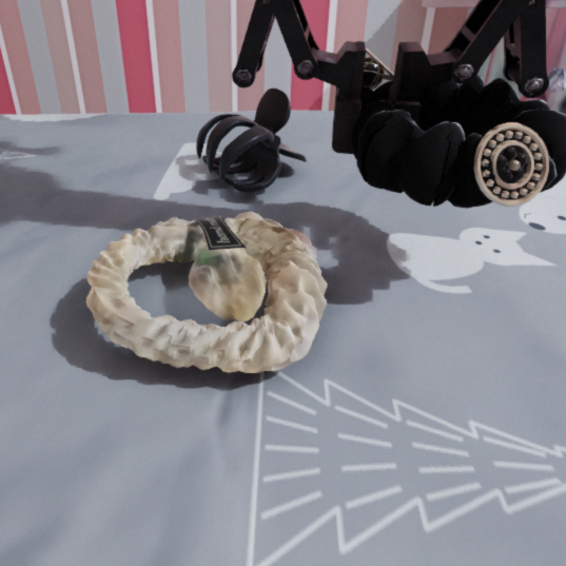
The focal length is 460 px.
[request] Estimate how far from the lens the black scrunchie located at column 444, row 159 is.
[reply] Roughly 0.12m.
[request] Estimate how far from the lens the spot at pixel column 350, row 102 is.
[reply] Roughly 0.14m.
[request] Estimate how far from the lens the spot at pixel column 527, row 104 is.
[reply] Roughly 0.14m.
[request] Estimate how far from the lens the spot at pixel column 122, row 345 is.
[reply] Roughly 0.12m.
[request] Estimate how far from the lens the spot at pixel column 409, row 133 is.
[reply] Roughly 0.13m.
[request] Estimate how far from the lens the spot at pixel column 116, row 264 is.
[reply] Roughly 0.13m.
